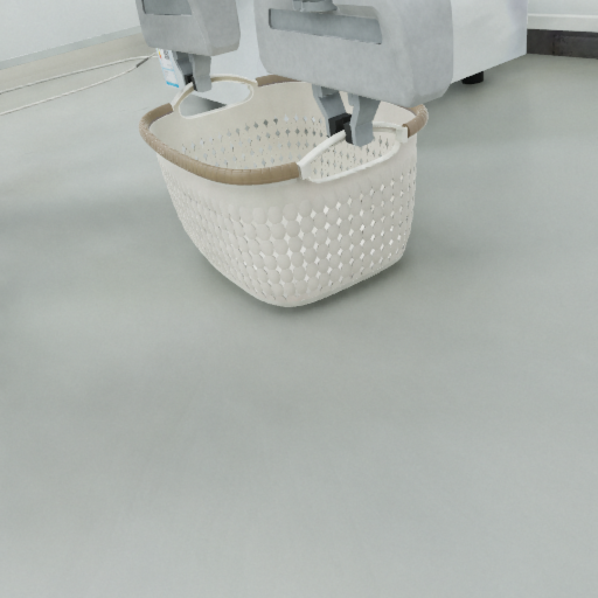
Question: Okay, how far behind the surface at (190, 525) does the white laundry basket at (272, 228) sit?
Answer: ~0.123m.

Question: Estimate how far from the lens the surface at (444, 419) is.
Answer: ~0.451m.

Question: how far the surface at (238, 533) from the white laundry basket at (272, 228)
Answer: ~0.253m.

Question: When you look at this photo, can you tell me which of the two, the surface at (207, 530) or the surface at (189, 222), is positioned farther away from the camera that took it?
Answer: The surface at (189, 222).

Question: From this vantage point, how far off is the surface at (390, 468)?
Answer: ~0.421m.

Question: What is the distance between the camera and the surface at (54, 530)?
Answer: ~0.424m.

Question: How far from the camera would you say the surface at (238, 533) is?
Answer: ~0.398m.

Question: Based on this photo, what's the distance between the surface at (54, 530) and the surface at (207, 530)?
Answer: ~0.111m.

